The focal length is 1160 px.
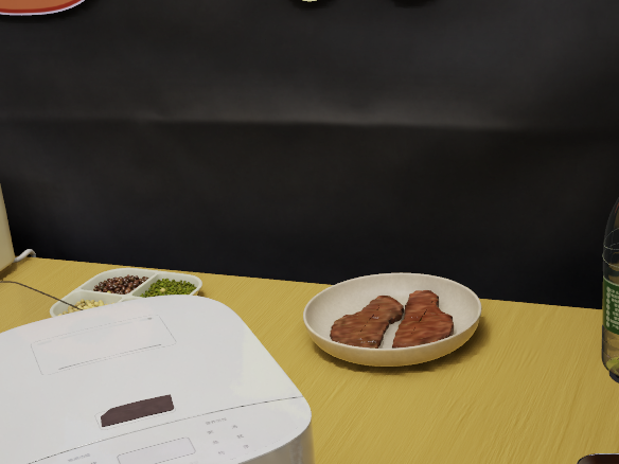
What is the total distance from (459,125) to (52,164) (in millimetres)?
622

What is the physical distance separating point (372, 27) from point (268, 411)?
0.788 meters

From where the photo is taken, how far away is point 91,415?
2.810 ft

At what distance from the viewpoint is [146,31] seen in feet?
5.382

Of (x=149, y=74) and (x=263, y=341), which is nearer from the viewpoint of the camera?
(x=263, y=341)

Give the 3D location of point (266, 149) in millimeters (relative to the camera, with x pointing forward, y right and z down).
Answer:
(1630, -60, -115)

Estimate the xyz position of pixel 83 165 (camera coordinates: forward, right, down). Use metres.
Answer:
(1.736, -0.338, -0.099)

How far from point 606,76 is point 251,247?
0.568 meters

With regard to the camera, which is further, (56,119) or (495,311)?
(56,119)

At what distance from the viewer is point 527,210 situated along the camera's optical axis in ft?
4.956

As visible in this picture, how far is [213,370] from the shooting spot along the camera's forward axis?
35.88 inches

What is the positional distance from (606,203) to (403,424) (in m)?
0.461

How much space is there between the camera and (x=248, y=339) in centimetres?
96.7

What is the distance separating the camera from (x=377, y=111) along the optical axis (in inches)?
60.49

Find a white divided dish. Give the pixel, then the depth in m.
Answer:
(108, 298), 1.494 m

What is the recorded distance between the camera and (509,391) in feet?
4.032

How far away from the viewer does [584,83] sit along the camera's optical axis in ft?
4.650

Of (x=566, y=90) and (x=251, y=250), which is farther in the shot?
(x=251, y=250)
